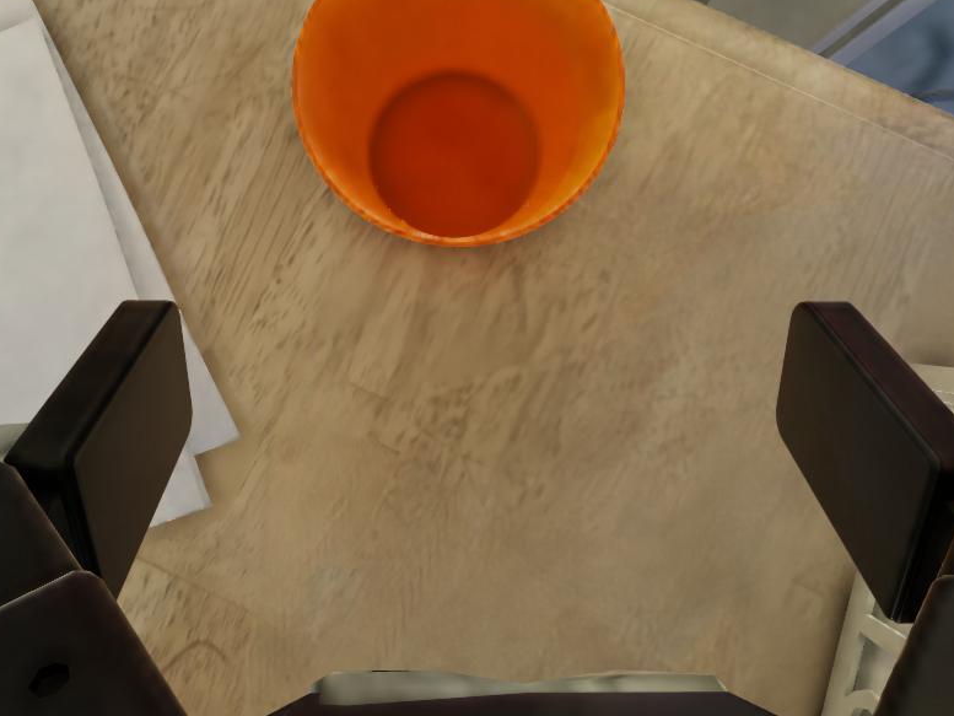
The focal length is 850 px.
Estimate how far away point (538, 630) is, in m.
0.268
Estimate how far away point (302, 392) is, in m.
0.274
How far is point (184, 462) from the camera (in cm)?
26.9
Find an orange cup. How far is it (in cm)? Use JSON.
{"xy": [408, 90], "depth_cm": 27.8}
